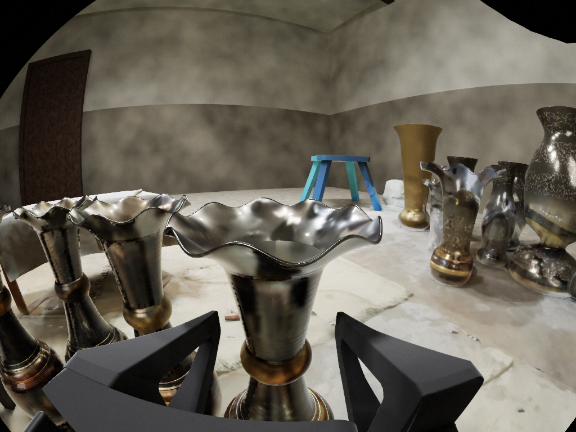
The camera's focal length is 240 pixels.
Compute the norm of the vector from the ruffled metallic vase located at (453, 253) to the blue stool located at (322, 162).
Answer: 1.347 metres.
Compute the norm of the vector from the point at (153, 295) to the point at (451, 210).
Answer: 0.725 metres.
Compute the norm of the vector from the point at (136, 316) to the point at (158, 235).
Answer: 0.065 metres.
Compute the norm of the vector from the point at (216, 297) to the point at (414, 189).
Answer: 1.135 metres.
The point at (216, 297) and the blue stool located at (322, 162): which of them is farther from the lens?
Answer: The blue stool located at (322, 162).
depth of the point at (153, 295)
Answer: 0.154 metres.
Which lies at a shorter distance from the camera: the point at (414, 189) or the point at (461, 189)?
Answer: The point at (461, 189).
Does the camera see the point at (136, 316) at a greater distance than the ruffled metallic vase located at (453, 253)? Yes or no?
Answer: No.
